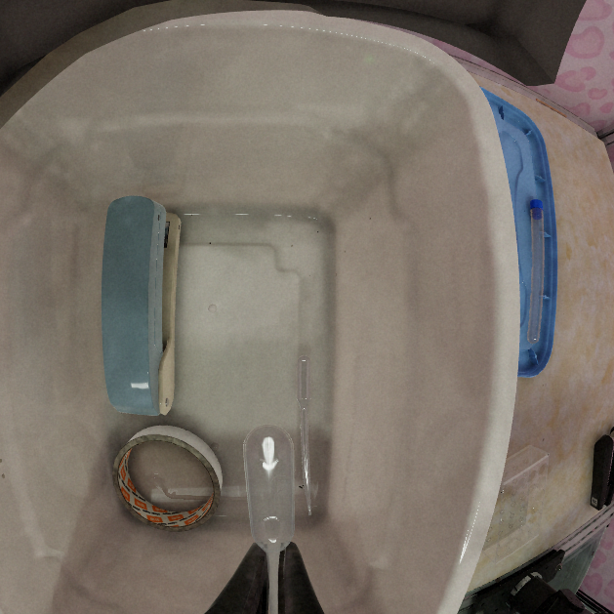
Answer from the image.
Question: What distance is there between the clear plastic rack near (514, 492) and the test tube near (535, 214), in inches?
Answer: 11.9

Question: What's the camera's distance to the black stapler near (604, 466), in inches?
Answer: 11.8

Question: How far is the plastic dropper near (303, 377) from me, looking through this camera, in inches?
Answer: 9.3

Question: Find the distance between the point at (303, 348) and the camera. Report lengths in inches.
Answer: 10.0

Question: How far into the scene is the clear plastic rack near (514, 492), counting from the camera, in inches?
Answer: 10.0

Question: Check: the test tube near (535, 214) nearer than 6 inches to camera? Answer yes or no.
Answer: no

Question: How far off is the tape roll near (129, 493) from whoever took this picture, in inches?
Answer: 8.1

